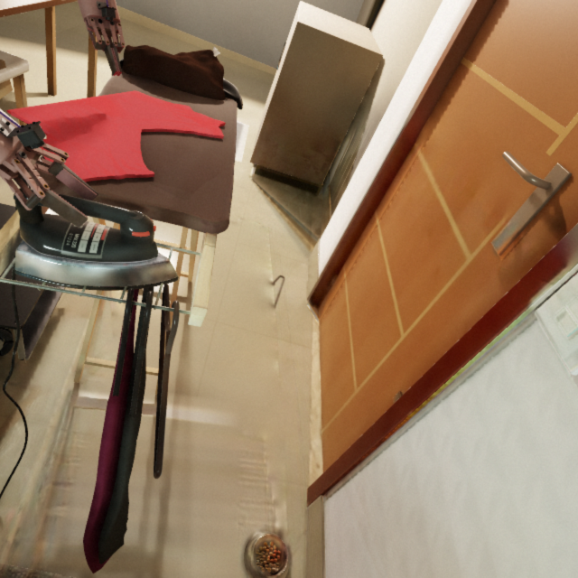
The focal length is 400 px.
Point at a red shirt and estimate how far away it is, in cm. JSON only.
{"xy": [114, 125], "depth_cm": 89.6}
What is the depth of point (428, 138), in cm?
139.8
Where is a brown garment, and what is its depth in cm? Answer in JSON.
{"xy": [200, 67], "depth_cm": 122.7}
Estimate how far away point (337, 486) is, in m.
1.206
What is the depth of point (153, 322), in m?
1.724
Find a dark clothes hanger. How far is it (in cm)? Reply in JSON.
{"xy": [163, 385], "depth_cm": 64.0}
